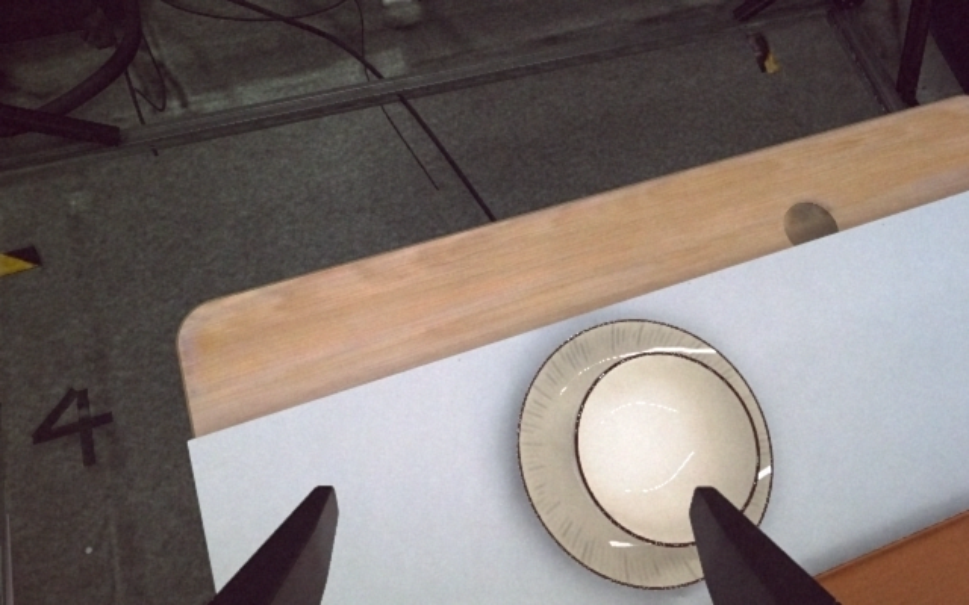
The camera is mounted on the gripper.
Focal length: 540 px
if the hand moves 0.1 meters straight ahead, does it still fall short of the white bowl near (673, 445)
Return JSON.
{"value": true}
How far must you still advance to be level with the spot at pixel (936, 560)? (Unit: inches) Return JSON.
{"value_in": 6.4}
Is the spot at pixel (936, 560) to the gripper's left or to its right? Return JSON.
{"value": "right"}
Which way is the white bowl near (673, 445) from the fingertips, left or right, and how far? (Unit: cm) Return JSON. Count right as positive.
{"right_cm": 12.8}
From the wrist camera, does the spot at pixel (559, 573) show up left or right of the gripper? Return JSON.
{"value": "right"}
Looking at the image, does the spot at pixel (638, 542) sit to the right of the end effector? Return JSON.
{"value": true}
